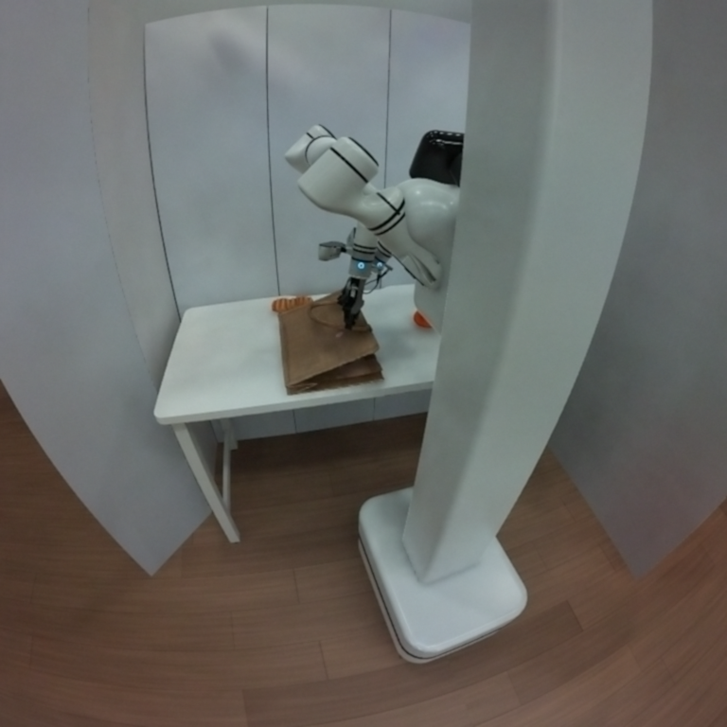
Please report the distance between the lens and the spot at (593, 76). I need it in centimetres. About 25.8 cm
Estimate the distance between the camera and the brown handbag at (302, 326). I need it in centimetres. About 111.6 cm
Can you tell how far the spot at (506, 90) is from the camera (centimetres)? About 31.7 cm
